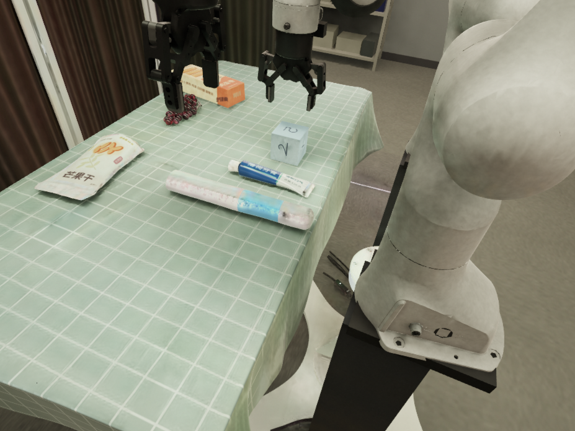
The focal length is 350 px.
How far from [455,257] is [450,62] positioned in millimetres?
213

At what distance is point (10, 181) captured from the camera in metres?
0.93

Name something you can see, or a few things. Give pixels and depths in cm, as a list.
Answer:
- blue numbered cube (288, 133): 80.8 cm
- white snack bag (74, 180): 71.0 cm

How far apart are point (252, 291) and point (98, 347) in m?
0.22

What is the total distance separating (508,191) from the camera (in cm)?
25.9

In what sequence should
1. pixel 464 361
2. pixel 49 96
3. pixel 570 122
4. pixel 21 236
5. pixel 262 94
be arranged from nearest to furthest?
pixel 570 122
pixel 464 361
pixel 21 236
pixel 49 96
pixel 262 94

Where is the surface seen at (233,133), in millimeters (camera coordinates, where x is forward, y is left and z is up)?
(934, 143, 218)

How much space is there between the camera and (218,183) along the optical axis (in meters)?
0.69

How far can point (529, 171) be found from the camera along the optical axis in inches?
9.43

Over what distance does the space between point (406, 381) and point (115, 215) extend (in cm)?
58.8

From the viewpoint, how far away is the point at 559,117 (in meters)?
0.22

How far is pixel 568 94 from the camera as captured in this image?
0.729ft

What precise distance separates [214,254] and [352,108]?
722mm

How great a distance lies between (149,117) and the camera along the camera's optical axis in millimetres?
963

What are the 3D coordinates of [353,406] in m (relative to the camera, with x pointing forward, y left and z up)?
(0.678, -0.127, -0.369)

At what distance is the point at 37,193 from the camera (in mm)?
701

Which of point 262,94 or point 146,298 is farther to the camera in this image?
point 262,94

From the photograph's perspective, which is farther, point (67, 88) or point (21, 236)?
point (67, 88)
